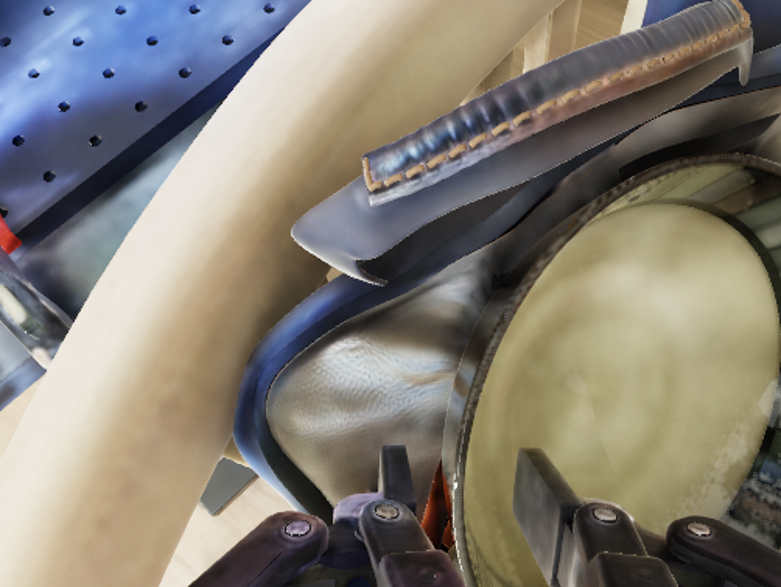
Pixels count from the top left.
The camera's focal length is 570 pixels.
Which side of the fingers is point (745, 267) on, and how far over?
Right: 13.3 centimetres.
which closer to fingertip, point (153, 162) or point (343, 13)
Point (343, 13).
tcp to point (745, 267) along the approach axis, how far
8.3 centimetres.
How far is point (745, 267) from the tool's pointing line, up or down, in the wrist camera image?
Up: 5.3 centimetres.
